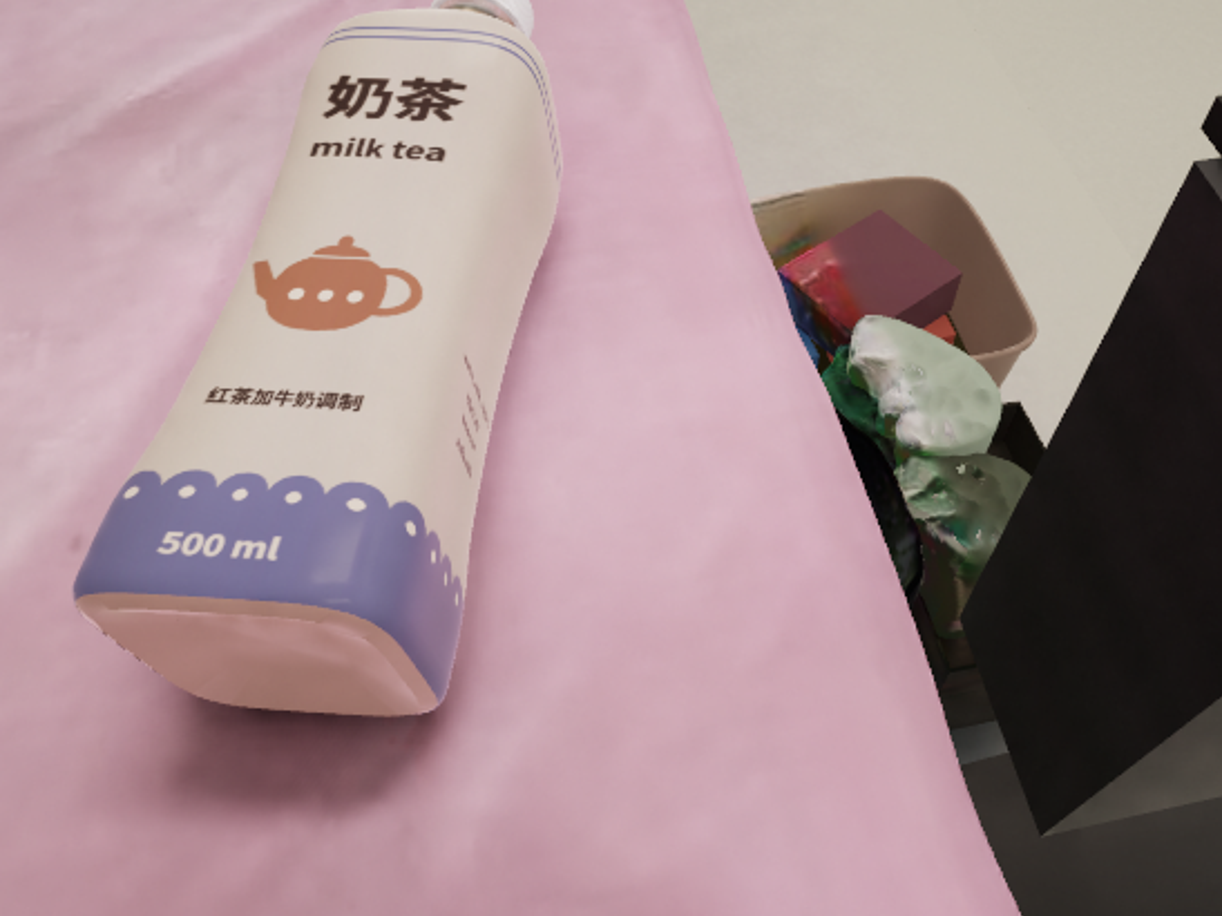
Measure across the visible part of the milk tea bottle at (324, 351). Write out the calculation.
Real size ~ 17.7 cm
Opposite edges: (244, 705), (402, 9)
Size in the image = sqrt((402 - 244)**2 + (705 - 9)**2) = 714 px
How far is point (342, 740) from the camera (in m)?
0.21
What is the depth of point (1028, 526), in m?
0.49
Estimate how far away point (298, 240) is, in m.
0.21
